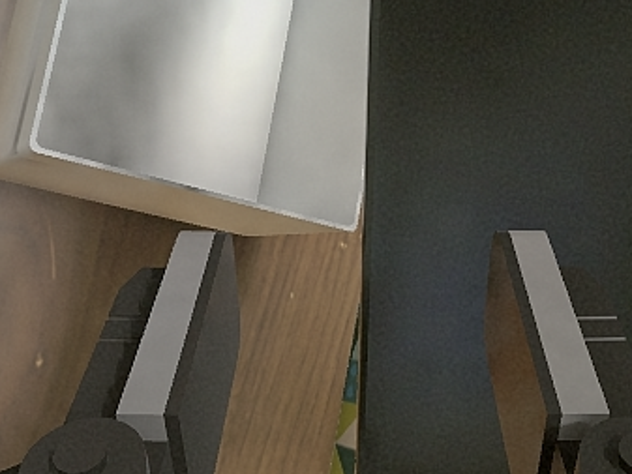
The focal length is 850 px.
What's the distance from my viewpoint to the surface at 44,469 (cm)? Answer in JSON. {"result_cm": 8.5}
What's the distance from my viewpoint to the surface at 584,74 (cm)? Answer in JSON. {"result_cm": 14.2}
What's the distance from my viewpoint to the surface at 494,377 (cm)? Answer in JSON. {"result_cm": 12.2}
